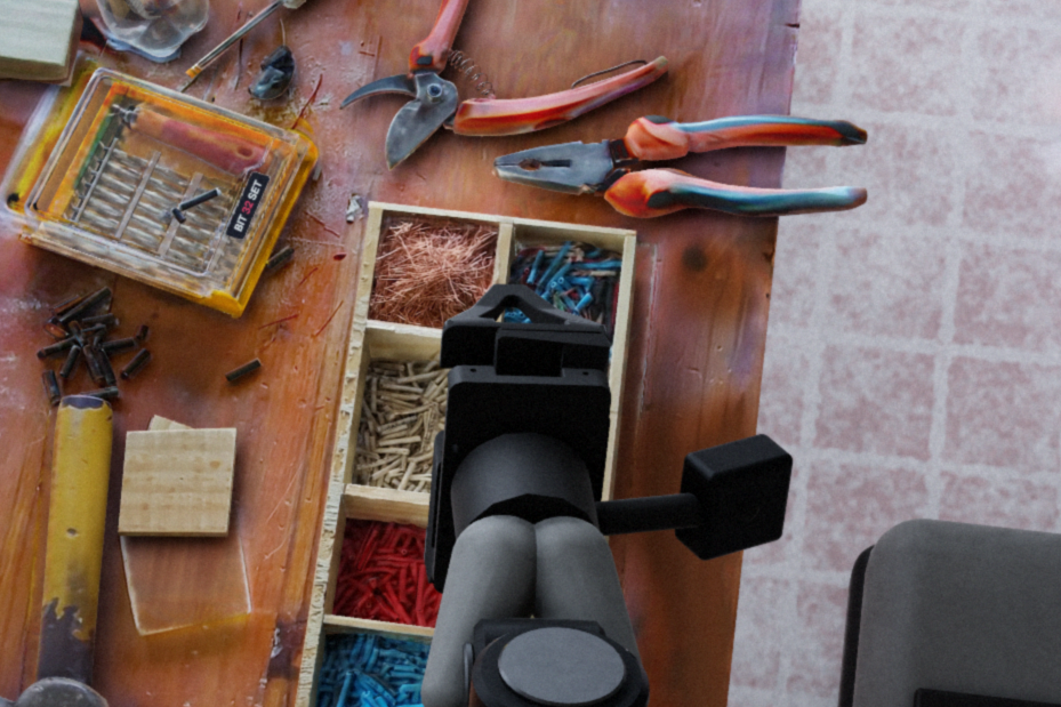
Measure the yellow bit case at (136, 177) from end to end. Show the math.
Actual size ≈ 12.5 cm
Edges: (54, 147), (282, 230)
Apparent size = √((282 - 54)² + (230 - 147)²) = 243 px
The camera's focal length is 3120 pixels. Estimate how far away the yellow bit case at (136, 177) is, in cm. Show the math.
Depth = focal length × actual size / apparent size = 3120 × 12.5 / 243 = 160.5 cm
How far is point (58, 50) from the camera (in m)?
1.639
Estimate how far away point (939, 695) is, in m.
2.103
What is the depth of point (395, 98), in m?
1.660
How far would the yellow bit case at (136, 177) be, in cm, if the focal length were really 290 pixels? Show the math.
Depth = focal length × actual size / apparent size = 290 × 12.5 / 243 = 14.9 cm
